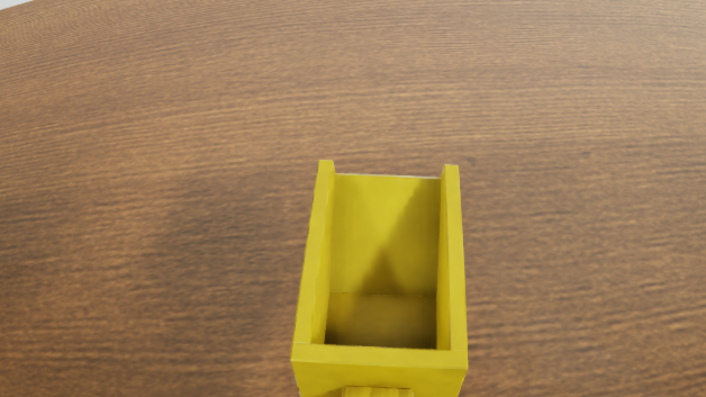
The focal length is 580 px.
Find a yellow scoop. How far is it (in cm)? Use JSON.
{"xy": [407, 242], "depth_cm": 11.8}
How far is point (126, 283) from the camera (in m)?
0.18
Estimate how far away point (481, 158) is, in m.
0.20
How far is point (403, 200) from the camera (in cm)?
11.8
